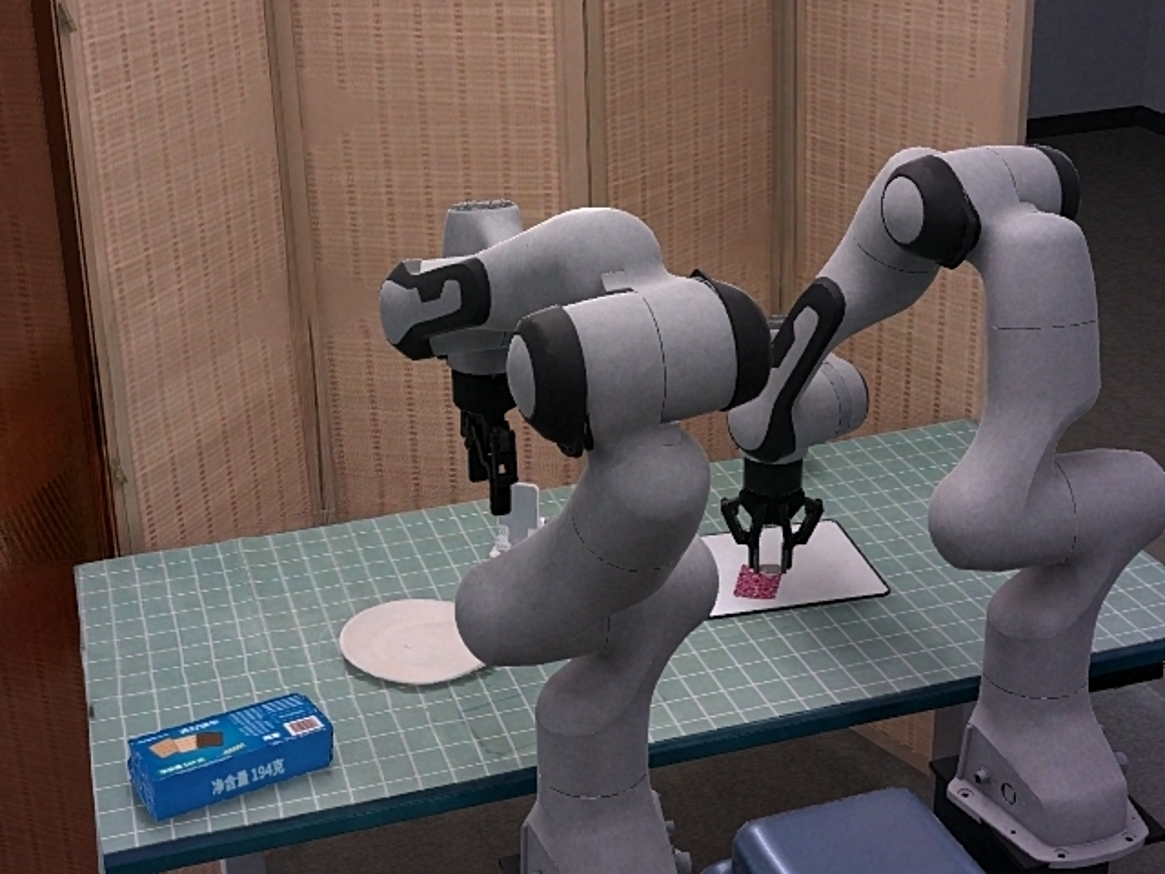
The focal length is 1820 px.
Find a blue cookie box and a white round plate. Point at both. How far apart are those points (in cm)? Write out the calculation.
Blue cookie box: pixel (253, 754), depth ≈ 200.2 cm
White round plate: pixel (412, 645), depth ≈ 229.3 cm
Difference in the image plane ≈ 17.0 cm
Depth difference = 229.3 − 200.2 = 29.1 cm
Straight-line distance = √(difference in the image plane² + depth difference²) = √(17.0² + 29.1²) = 33.7 cm
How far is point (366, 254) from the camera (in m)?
2.822
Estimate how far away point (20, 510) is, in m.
2.596
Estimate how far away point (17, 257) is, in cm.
242.9
